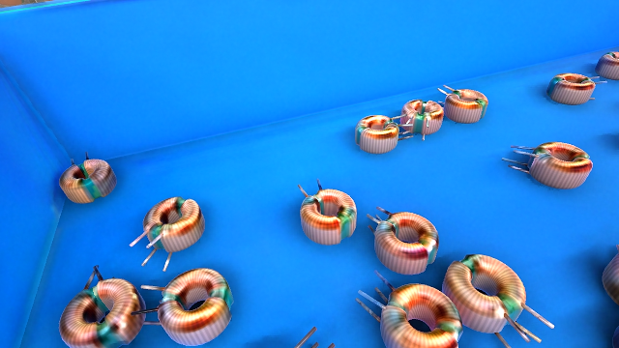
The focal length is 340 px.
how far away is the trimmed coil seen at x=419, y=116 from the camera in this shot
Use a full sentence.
The trimmed coil seen at x=419, y=116 has a depth from the camera of 17.8 cm.
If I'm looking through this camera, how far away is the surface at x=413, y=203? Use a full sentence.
The depth at the surface at x=413, y=203 is 14.4 cm.
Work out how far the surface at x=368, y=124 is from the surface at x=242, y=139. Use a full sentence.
The direct distance between the surface at x=368, y=124 and the surface at x=242, y=139 works out to 7.0 cm.
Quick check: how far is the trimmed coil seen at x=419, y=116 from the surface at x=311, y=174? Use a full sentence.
The trimmed coil seen at x=419, y=116 and the surface at x=311, y=174 sit about 6.5 cm from each other.
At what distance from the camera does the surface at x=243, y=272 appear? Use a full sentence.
Looking through the camera, the surface at x=243, y=272 is about 12.3 cm away.
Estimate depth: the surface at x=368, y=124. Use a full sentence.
The depth of the surface at x=368, y=124 is 17.5 cm.
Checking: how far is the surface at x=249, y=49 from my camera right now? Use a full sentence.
The surface at x=249, y=49 lies at roughly 17.6 cm from the camera.
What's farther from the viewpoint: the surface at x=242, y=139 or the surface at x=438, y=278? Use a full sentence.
Seen from the camera, of the surface at x=242, y=139 and the surface at x=438, y=278 the further one is the surface at x=242, y=139.
